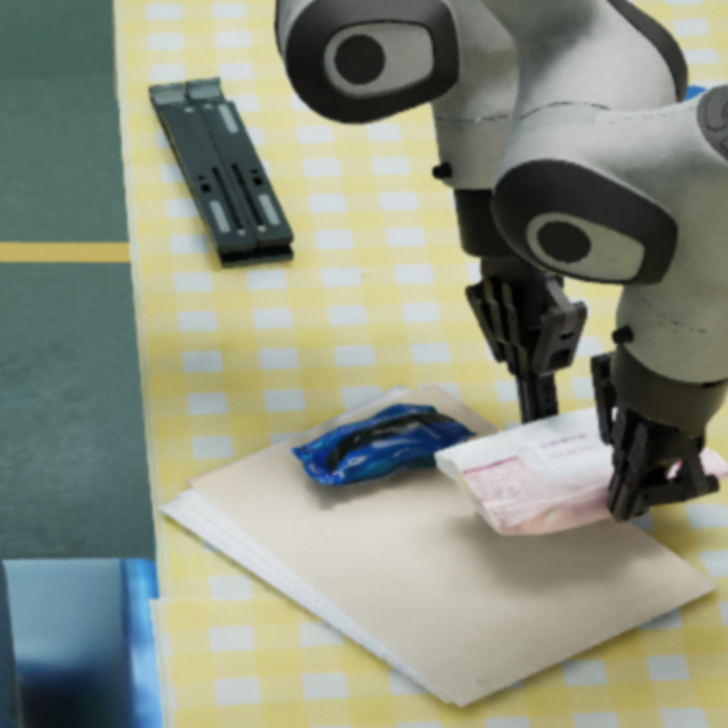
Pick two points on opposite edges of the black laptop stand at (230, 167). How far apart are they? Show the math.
Actual size ≈ 6.1 cm
Edges: (187, 187), (258, 156)
Size in the image = sqrt((258 - 187)^2 + (187 - 156)^2) = 77 px
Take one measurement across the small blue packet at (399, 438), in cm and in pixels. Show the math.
Actual size ≈ 11.5 cm
Edges: (301, 462), (463, 424)
Size in the image = sqrt((463 - 301)^2 + (462 - 424)^2) = 166 px
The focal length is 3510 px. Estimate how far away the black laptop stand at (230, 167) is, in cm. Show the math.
Depth = focal length * actual size / size in the image = 3510 * 6.1 / 77 = 278.1 cm
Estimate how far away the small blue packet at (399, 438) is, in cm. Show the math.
Depth = focal length * actual size / size in the image = 3510 * 11.5 / 166 = 243.2 cm
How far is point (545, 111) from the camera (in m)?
2.057
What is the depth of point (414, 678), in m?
2.205
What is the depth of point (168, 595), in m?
2.284
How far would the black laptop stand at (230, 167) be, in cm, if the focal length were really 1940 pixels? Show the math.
Depth = focal length * actual size / size in the image = 1940 * 6.1 / 77 = 153.7 cm
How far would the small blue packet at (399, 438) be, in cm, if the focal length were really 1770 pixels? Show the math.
Depth = focal length * actual size / size in the image = 1770 * 11.5 / 166 = 122.6 cm
